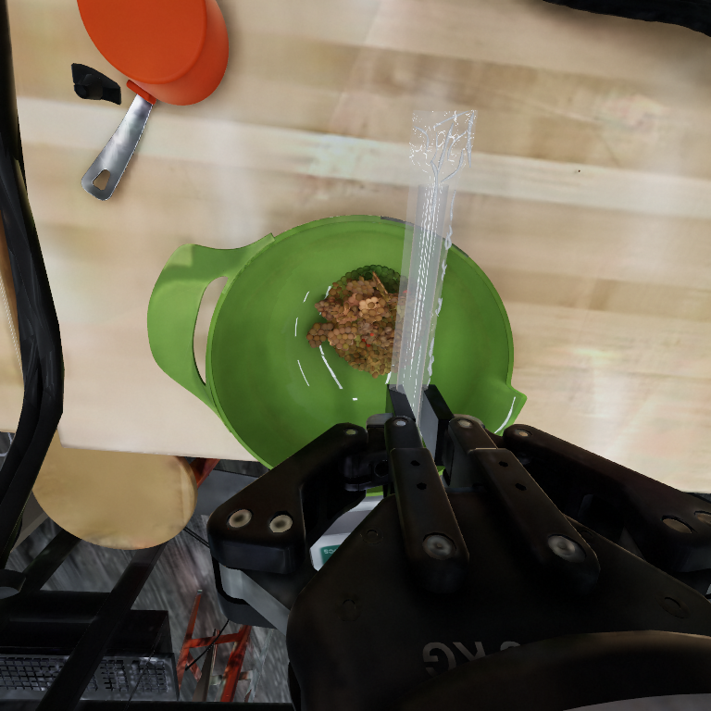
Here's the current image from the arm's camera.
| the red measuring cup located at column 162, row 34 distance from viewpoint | 7.6 inches |
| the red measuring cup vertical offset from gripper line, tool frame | up 7.4 inches |
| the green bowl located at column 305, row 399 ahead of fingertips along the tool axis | 4.4 inches |
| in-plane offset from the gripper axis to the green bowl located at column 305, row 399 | left 2.6 inches, then down 2.0 inches |
